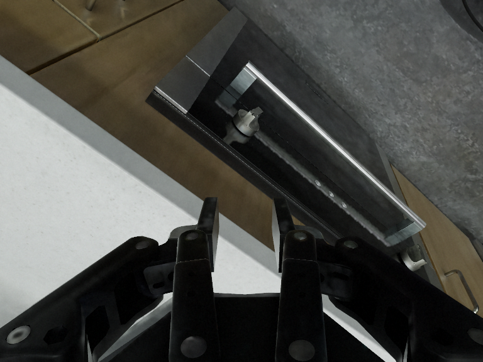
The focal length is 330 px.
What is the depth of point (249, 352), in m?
0.08
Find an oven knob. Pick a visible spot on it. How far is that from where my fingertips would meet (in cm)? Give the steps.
Where the fingertips would meet: pixel (244, 212), depth ≈ 17.8 cm
Oven knob: pixel (246, 121), depth ≈ 42.8 cm
Forward = object depth − fingertip depth = 42.8 − 17.8 = 25.0 cm
Right of the fingertips ≈ 0.4 cm
Down from the fingertips ≈ -9.4 cm
Distance = √(forward² + right² + down²) = √(25.0² + 0.4² + (-9.4)²) = 26.7 cm
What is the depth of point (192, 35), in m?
0.61
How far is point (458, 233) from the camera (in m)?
1.14
